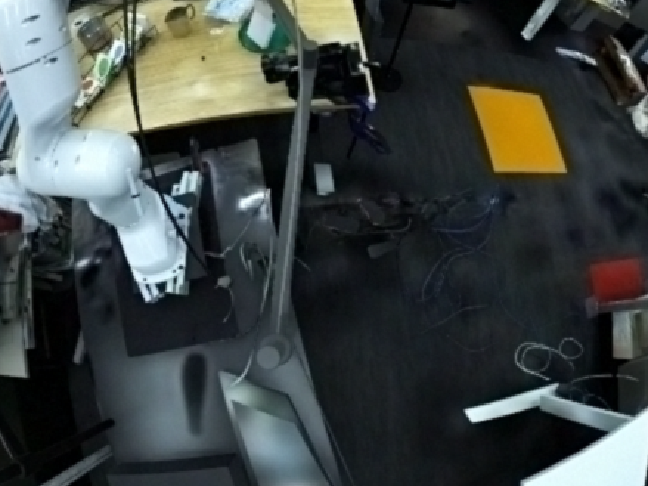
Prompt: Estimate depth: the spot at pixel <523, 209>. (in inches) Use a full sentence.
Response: Measured from the camera, the spot at pixel <523, 209> is 64.9 inches away.

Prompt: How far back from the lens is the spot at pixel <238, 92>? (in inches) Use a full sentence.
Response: The distance between the lens and the spot at pixel <238, 92> is 33.6 inches.

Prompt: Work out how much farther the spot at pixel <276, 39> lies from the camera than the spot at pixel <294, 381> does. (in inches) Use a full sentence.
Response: Depth-wise, the spot at pixel <276, 39> exceeds the spot at pixel <294, 381> by 6.3 inches.

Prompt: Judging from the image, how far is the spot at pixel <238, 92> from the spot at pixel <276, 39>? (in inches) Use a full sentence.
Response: The estimated distance from the spot at pixel <276, 39> to the spot at pixel <238, 92> is 9.0 inches.

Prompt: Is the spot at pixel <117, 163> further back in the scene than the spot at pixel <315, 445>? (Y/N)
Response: N

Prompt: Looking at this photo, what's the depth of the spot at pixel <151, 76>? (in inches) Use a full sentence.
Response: The distance from the camera to the spot at pixel <151, 76> is 33.9 inches.

